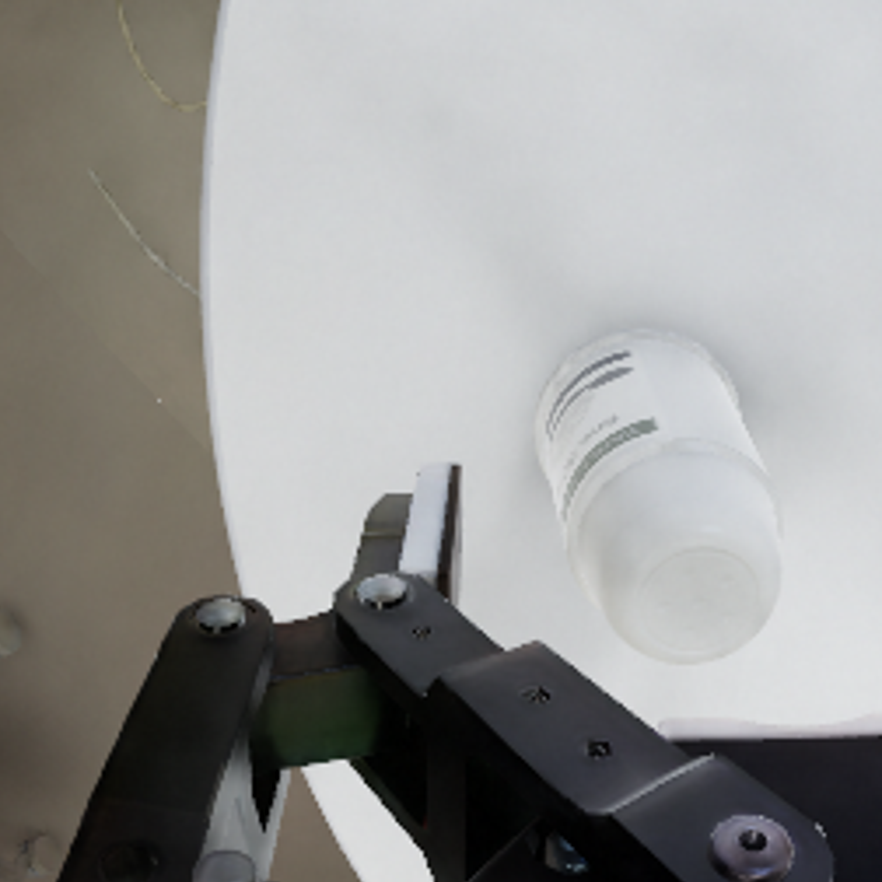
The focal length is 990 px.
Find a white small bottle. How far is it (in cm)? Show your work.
Position in the image: (659, 428)
Opposite edges: (560, 530), (762, 463)
Apparent span = √((762 − 560)² + (530 − 463)²) = 213 px
Physical span ≈ 3.7 cm
Depth = focal length × physical span ÷ apparent span = 990 × 3.7 ÷ 213 = 17.2 cm
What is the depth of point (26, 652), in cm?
116.3
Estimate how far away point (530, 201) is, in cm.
19.4
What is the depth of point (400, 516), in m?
0.144
